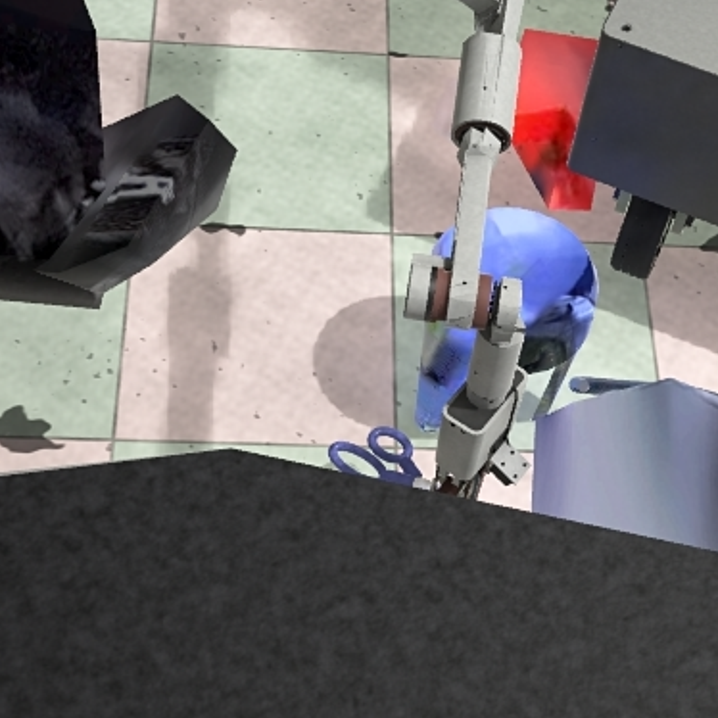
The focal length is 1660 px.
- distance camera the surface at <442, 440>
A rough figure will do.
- 147 centimeters
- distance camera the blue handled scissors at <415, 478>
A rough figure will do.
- 163 centimeters
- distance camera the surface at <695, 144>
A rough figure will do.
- 163 centimeters
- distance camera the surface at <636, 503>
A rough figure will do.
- 79 centimeters
